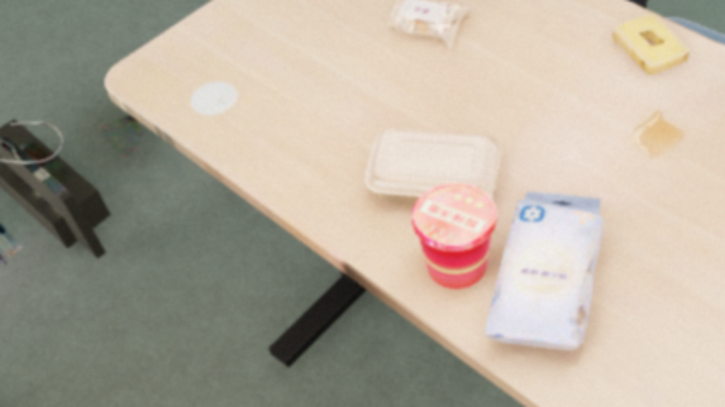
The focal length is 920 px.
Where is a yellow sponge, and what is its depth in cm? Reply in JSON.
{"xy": [662, 50], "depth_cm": 143.2}
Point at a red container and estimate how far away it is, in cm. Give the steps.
Position in the image: (447, 269)
Edges: (426, 266), (487, 261)
Size in the image = sqrt((487 - 426)**2 + (266 - 261)**2) = 61 px
Real size ~ 8.0 cm
Distance = focal length * real size / size in the image = 920 * 8.0 / 61 = 120.7 cm
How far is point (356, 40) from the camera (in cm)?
153.8
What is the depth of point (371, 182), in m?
1.292
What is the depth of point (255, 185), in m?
1.365
